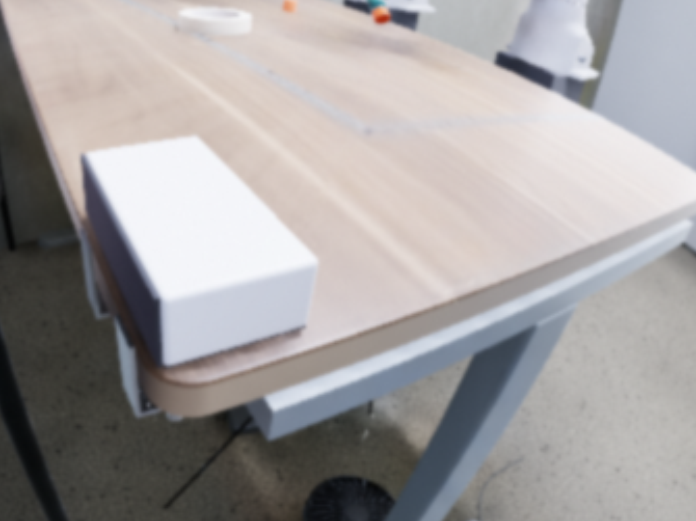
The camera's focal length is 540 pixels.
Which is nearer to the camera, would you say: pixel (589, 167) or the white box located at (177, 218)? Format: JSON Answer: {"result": "white box located at (177, 218)"}
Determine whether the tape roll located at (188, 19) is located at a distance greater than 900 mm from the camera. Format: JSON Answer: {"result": false}
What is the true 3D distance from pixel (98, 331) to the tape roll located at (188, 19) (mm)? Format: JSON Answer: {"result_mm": 942}
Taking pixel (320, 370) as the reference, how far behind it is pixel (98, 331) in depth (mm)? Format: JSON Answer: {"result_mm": 1080}
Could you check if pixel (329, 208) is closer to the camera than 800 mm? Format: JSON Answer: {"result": true}
